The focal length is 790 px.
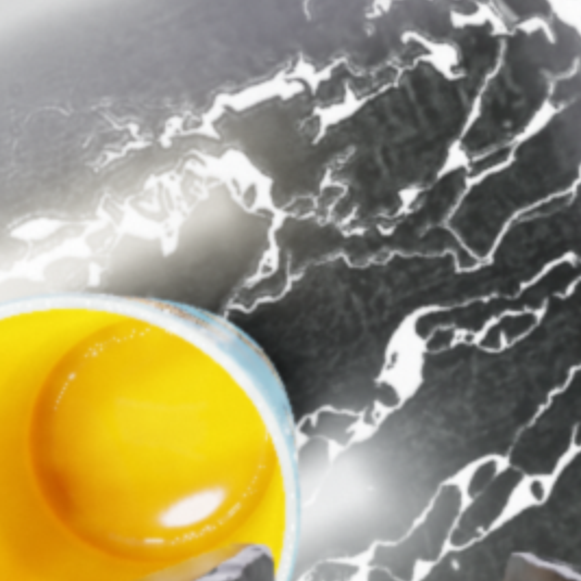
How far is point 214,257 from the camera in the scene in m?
0.27

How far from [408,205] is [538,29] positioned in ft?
0.25

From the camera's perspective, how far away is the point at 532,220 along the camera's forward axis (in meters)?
0.27

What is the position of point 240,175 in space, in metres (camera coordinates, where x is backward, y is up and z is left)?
(-0.267, 0.038, 0.016)

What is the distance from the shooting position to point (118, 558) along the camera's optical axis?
0.25 metres

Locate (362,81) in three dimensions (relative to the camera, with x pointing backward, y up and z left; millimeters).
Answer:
(-268, 69, -25)

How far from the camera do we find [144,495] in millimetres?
254

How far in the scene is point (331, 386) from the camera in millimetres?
265

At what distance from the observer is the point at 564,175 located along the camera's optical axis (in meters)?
0.27

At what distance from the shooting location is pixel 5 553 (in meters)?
0.21

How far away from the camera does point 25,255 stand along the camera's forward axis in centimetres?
26.5

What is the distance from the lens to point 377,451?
26.4 centimetres

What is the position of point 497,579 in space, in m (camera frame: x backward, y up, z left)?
(-0.263, -0.099, -0.071)
